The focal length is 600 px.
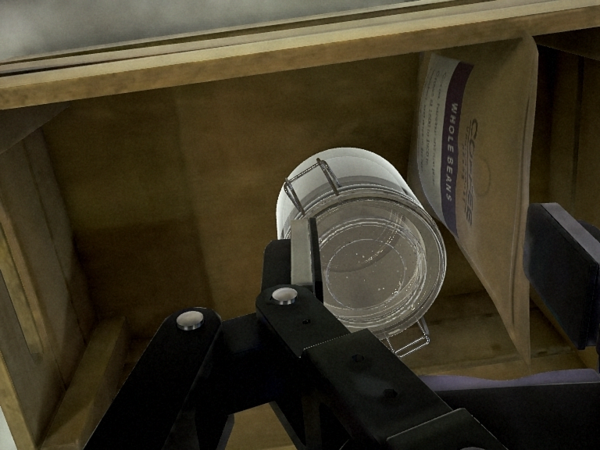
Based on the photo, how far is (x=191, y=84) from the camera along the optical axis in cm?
37.9

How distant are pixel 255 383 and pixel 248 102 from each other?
0.290m

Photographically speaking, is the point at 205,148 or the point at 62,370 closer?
the point at 62,370

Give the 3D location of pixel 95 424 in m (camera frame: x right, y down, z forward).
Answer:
(-0.119, 0.116, 0.348)

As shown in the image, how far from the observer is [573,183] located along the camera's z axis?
386 mm

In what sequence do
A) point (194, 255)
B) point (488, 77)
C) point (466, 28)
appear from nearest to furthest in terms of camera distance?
1. point (466, 28)
2. point (488, 77)
3. point (194, 255)

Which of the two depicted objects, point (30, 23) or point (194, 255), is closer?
point (30, 23)

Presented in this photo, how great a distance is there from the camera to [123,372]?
0.412 metres

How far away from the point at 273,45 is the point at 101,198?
7.72 inches

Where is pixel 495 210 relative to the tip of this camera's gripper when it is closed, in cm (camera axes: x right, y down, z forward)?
(5.4, -1.0, 9.5)

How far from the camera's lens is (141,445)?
8.7 centimetres

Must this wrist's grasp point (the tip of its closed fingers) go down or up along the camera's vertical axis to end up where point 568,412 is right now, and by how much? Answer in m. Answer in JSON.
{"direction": "down", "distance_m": 0.025}

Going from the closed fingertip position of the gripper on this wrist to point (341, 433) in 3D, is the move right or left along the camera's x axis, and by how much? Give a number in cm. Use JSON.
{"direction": "left", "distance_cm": 2.6}

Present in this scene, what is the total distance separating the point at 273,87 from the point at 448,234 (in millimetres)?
163

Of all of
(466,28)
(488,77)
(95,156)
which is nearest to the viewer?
(466,28)

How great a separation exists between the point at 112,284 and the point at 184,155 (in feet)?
0.366

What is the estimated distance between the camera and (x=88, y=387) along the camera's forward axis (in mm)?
364

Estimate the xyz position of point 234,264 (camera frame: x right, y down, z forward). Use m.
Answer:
(-0.047, 0.028, 0.430)

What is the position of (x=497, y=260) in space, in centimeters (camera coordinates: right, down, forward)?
(9.0, 1.6, 27.3)

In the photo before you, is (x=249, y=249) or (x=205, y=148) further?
(x=249, y=249)

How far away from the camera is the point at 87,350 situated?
40.2cm

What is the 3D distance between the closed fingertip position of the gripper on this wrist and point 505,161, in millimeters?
104

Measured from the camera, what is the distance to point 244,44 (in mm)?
282

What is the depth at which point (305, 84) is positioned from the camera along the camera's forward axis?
38.4 cm

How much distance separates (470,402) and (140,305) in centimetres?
37.6

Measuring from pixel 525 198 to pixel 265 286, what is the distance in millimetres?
134

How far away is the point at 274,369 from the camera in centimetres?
11.9
